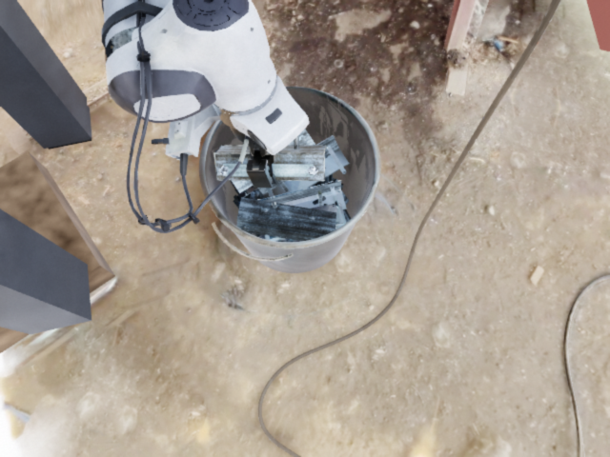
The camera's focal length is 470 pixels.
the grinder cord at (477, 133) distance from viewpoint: 63.0 centimeters
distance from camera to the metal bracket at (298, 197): 90.1 centimeters
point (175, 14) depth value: 44.1 centimeters
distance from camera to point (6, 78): 90.0 centimeters
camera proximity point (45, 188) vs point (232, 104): point (232, 104)
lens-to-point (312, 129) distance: 95.6 centimeters
